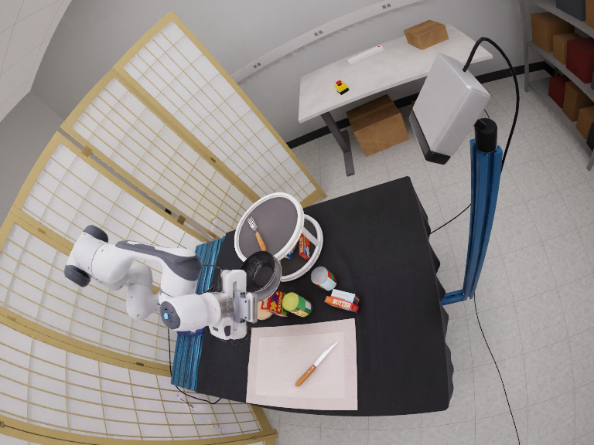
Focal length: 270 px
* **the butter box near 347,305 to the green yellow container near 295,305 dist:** 6.7 in.
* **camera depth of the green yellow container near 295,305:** 33.2 in.
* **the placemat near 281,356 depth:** 34.4 in.
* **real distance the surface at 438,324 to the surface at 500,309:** 34.5 in.
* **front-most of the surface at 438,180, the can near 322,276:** The can near 322,276.
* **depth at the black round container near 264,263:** 33.3 in.
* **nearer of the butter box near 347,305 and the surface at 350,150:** The butter box near 347,305.
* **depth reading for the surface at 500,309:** 44.2 in.
